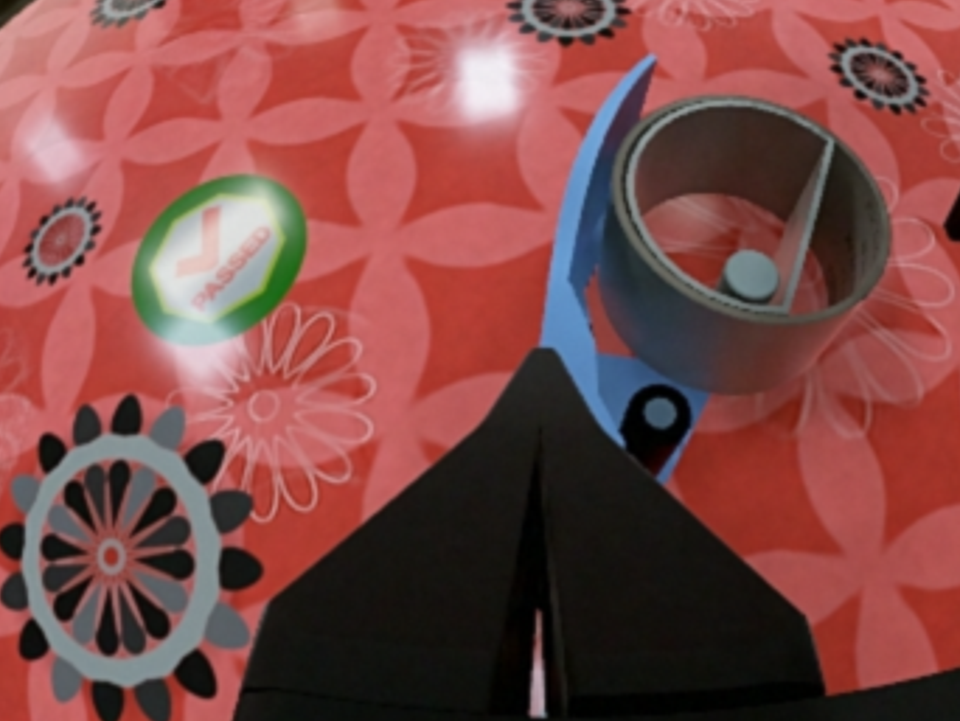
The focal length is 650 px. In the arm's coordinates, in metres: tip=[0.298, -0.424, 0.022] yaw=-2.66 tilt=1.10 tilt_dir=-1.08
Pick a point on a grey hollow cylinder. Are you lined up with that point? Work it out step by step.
Grey hollow cylinder: pixel (736, 366)
Spot straight below the gripper: (543, 404)
Error right in the image ≈ 0.053 m
Error up in the image ≈ 0.023 m
Image right, in the arm's axes = (cos(yaw), sin(yaw)) = (cos(-2.66), sin(-2.66)) = (-0.886, -0.463)
Image up, in the arm's axes = (-sin(yaw), cos(yaw)) = (0.463, -0.886)
Move = error right × image right + error up × image up = 0.053 × (-0.886, -0.463) + 0.023 × (0.463, -0.886) = (-0.036, -0.045) m
New position = tip + move = (0.298, -0.424) + (-0.036, -0.045) = (0.262, -0.469) m
Length of the move = √((-0.036)² + (-0.045)²) = 0.058 m
Lined up (within 0.02 m)? 0.058 ≥ 0.02, so no
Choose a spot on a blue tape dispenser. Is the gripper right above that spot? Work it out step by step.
Blue tape dispenser: pixel (742, 147)
Spot straight below the gripper: (543, 404)
Error right in the image ≈ 0.063 m
Error up in the image ≈ 0.098 m
Image right, in the arm's axes = (cos(yaw), sin(yaw)) = (cos(-2.66), sin(-2.66)) = (-0.886, -0.463)
Image up, in the arm's axes = (-sin(yaw), cos(yaw)) = (0.463, -0.886)
Move = error right × image right + error up × image up = 0.063 × (-0.886, -0.463) + 0.098 × (0.463, -0.886) = (-0.010, -0.116) m
New position = tip + move = (0.298, -0.424) + (-0.010, -0.116) = (0.288, -0.540) m
Length of the move = √((-0.010)² + (-0.116)²) = 0.116 m
Lined up (within 0.02 m)? 0.116 ≥ 0.02, so no
